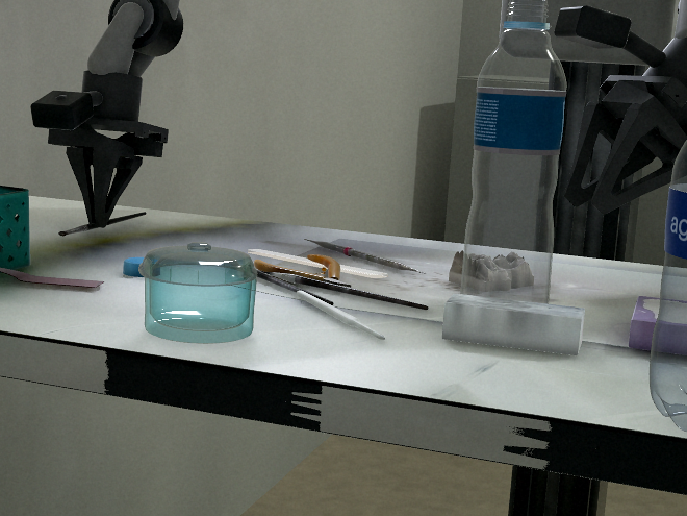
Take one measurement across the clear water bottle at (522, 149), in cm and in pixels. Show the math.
Physical size ~ 5.9 cm
Endpoints: (473, 145), (559, 152)
Size in the image = sqrt((559 - 473)**2 + (152 - 145)**2) = 86 px
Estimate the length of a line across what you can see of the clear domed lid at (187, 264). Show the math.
Physical size ~ 7.3 cm
Endpoints: (140, 264), (253, 264)
Size in the image = 253 - 140 = 113 px
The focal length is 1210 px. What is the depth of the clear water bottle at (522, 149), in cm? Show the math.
Depth = focal length * physical size / size in the image = 1210 * 5.9 / 86 = 83.0 cm
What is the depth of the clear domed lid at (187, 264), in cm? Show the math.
Depth = focal length * physical size / size in the image = 1210 * 7.3 / 113 = 78.2 cm
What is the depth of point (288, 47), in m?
2.346
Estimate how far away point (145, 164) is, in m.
1.841
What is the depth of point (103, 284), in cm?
94.4
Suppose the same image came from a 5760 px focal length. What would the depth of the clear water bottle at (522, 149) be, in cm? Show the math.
Depth = focal length * physical size / size in the image = 5760 * 5.9 / 86 = 395.2 cm
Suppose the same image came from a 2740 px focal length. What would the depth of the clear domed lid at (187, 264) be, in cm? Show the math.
Depth = focal length * physical size / size in the image = 2740 * 7.3 / 113 = 177.0 cm
